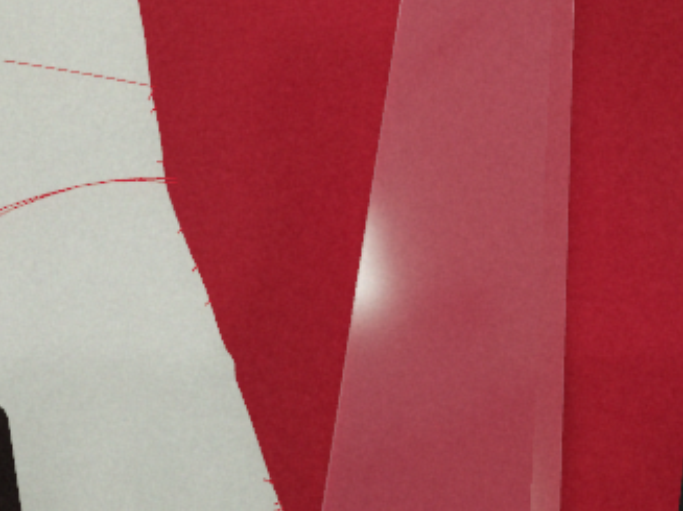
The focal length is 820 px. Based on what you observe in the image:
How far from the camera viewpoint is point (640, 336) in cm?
13.1

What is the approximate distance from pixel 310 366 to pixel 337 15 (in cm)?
7.6

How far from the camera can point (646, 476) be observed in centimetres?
12.1

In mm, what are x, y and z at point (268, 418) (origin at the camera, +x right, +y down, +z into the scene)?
(-11, 26, 130)

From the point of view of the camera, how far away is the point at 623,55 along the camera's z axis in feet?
0.52

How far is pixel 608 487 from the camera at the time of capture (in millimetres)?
120

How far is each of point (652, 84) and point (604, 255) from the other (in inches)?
1.57

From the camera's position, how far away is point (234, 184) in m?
0.15

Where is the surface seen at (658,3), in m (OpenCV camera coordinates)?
(0.065, -0.052, 0.166)

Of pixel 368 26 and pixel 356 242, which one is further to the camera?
pixel 368 26

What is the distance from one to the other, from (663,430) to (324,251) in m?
0.06

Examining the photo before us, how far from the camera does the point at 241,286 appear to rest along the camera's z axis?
0.14 m

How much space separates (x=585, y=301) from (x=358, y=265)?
0.04 m

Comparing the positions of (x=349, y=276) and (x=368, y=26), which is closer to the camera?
(x=349, y=276)

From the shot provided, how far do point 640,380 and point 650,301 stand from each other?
14 millimetres

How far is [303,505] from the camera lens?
123 millimetres

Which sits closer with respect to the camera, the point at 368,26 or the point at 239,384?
the point at 239,384

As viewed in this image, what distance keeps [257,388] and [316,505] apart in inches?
0.83

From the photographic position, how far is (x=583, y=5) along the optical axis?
167 millimetres

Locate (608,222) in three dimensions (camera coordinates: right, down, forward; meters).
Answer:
(0.047, -0.006, 0.142)

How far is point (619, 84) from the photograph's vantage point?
15.6cm
